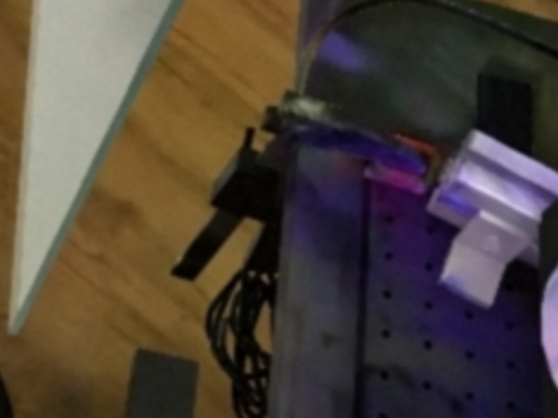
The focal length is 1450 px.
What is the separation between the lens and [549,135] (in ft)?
3.157

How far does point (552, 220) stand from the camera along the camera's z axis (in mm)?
834

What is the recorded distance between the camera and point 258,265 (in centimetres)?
100.7

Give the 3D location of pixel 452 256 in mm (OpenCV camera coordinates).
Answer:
(100, 27, 861)

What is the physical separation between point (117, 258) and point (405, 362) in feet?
2.925

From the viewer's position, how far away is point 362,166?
89.5 centimetres

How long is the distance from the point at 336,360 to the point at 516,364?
106 millimetres

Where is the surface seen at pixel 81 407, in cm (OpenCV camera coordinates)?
(-21.4, 21.7, 156.5)

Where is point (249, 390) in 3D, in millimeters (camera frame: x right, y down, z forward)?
(-21, 131, 1045)

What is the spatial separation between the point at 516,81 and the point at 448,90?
2.02 inches

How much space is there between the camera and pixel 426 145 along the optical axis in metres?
0.887

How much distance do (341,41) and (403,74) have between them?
45mm

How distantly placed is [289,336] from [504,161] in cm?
16.4

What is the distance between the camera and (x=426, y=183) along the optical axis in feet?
2.868

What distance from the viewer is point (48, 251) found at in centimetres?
139.9

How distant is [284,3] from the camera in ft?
6.454

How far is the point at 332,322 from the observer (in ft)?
2.730
